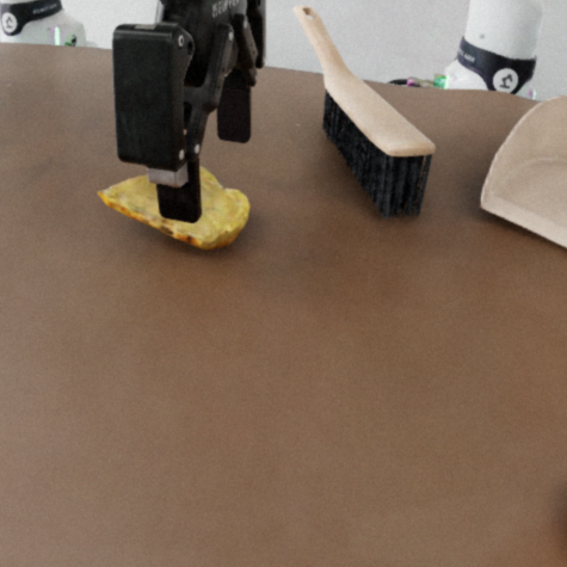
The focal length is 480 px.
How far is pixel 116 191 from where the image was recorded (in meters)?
0.266

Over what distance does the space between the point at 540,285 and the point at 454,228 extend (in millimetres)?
74

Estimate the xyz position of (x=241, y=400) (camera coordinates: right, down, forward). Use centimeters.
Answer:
(-1.9, 5.4, 21.5)

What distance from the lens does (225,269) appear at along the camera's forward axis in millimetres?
276

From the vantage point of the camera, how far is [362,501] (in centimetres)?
18.3

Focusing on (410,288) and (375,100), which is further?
(375,100)

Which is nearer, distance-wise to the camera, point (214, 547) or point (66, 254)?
point (214, 547)

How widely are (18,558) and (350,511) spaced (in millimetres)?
130

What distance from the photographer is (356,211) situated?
0.326 m

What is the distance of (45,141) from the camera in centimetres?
36.5

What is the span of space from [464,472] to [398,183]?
0.187m

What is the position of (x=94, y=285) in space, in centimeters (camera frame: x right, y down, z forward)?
(-10.5, 0.5, 25.6)

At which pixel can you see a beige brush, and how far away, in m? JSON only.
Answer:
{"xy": [356, 131], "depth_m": 0.333}

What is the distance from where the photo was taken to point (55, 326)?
0.232 meters

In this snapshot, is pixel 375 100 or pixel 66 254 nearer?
pixel 66 254

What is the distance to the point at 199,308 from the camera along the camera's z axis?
0.253m

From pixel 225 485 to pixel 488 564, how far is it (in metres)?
0.110

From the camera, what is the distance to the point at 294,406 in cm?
21.5
